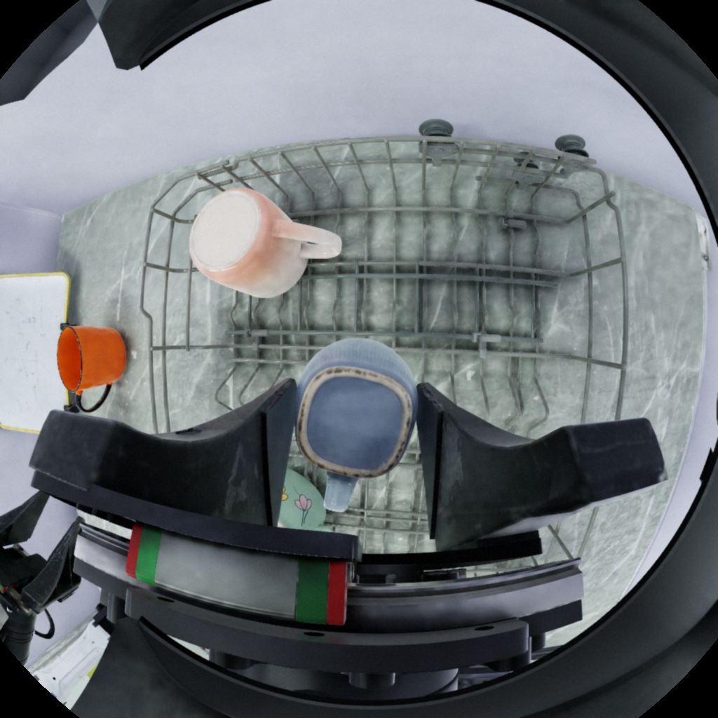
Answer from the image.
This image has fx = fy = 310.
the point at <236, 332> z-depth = 32 cm
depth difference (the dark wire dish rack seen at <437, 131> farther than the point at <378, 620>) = 17 cm
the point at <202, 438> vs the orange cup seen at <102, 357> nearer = The point at <202, 438>
